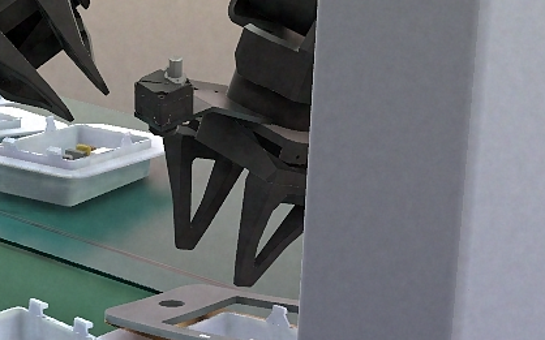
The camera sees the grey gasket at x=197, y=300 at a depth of 48 inches.
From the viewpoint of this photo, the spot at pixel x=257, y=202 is 45 inches away.
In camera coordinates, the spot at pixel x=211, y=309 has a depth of 48 inches.
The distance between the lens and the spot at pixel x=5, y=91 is 51 inches.
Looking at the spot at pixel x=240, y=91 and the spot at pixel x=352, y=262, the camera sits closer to the spot at pixel x=352, y=262.
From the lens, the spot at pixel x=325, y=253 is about 22 inches away.
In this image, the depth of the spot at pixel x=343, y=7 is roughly 22 inches.
